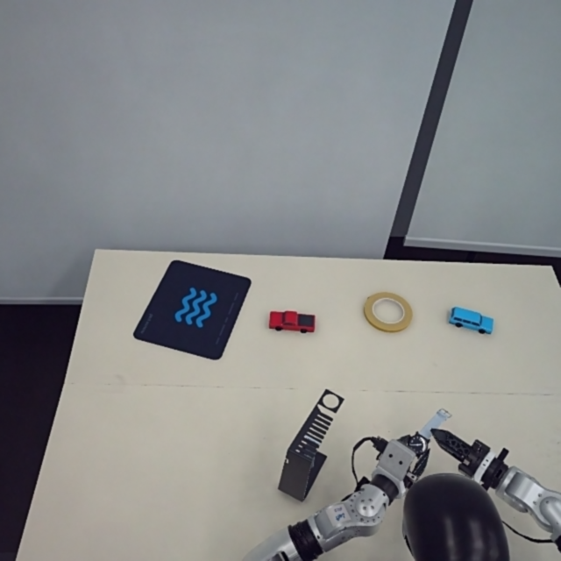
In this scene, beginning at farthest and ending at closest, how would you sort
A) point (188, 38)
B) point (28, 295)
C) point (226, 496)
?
point (28, 295) > point (188, 38) > point (226, 496)

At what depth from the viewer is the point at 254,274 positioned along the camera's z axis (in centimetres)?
161.4

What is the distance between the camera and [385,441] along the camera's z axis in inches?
42.71

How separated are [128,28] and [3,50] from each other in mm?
263

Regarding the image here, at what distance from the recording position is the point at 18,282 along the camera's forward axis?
1857 millimetres

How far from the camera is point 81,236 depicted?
1728 millimetres

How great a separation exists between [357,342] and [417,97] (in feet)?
1.880

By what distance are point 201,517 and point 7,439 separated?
1.158m

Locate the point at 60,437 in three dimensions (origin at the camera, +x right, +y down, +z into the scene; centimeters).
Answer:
(-44.3, 31.6, 129.3)

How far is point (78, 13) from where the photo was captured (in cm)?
126.7

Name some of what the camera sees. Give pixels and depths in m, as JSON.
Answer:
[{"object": "red toy car", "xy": [288, 323], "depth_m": 1.484}, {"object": "blue toy car", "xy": [460, 316], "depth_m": 1.532}, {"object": "black stand", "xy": [299, 472], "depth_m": 1.154}, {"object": "yellow tape roll", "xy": [407, 312], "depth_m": 1.554}]

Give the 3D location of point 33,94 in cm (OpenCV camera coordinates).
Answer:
(-53.5, -40.4, 139.6)

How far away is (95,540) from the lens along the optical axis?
3.832 ft

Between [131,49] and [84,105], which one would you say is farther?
[84,105]

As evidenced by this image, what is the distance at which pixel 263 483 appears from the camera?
126.0 centimetres

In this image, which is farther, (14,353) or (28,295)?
(14,353)

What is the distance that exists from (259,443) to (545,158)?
3.306ft

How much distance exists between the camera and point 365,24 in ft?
4.306
